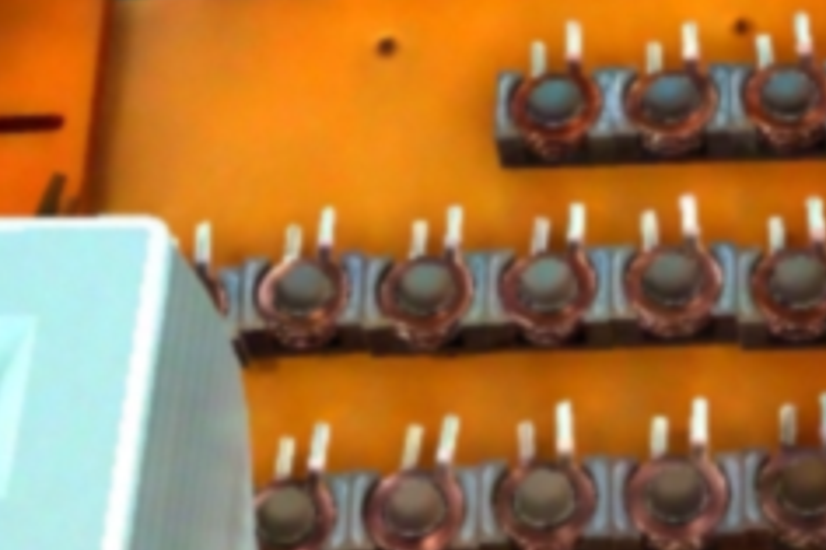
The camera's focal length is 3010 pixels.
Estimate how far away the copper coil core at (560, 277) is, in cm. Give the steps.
Physical size ~ 3.2 cm
Edge pixels: (487, 281), (608, 276)
Apparent size = sqrt((608 - 487)**2 + (281 - 276)**2) = 121 px
Distance = focal length * physical size / apparent size = 3010 * 3.2 / 121 = 79.6 cm
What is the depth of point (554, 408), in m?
0.78
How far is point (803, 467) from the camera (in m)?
0.74
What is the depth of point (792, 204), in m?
0.81
